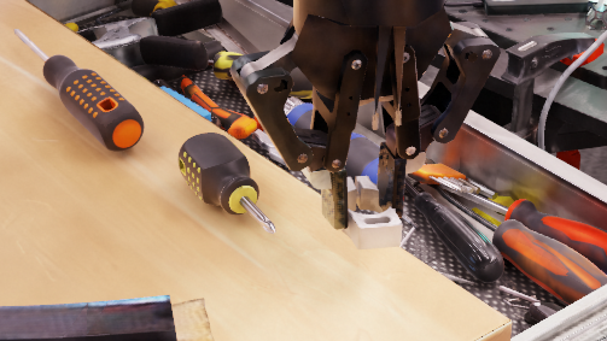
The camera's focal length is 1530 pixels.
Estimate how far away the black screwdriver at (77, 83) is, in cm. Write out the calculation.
True size ≈ 2.7 cm
Edge pixels: (61, 99), (91, 70)
Size in the image = √((91 − 61)² + (99 − 70)²) = 42 px
Depth = focal length × true size / size in the image = 1530 × 2.7 / 42 = 98.4 cm
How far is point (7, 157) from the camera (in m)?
0.939
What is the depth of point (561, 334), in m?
0.951
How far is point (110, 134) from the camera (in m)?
0.926
